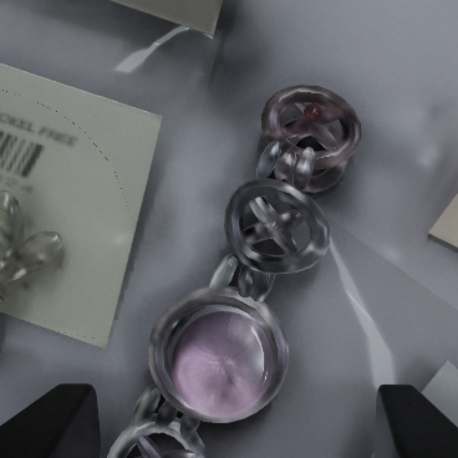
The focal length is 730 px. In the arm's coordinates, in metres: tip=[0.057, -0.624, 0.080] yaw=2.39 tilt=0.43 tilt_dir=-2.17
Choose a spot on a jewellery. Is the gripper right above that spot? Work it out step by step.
Jewellery: at (198, 361)
Spot straight below the gripper: (246, 406)
Gap right in the image ≈ -0.007 m
Gap up in the image ≈ 0.006 m
Image right, in the arm's axes = (cos(yaw), sin(yaw)) = (cos(2.39), sin(2.39)) = (-0.731, 0.683)
Image up, in the arm's axes = (-sin(yaw), cos(yaw)) = (-0.683, -0.731)
Move = gap right × image right + gap up × image up = -0.007 × (-0.731, 0.683) + 0.006 × (-0.683, -0.731) = (0.001, -0.009) m
Goal = tip + move = (0.057, -0.624) + (0.001, -0.009) = (0.058, -0.633) m
Length of the move = √(0.001² + (-0.009)²) = 0.009 m
Lined up (within 0.02 m)? 0.009 < 0.02, so yes
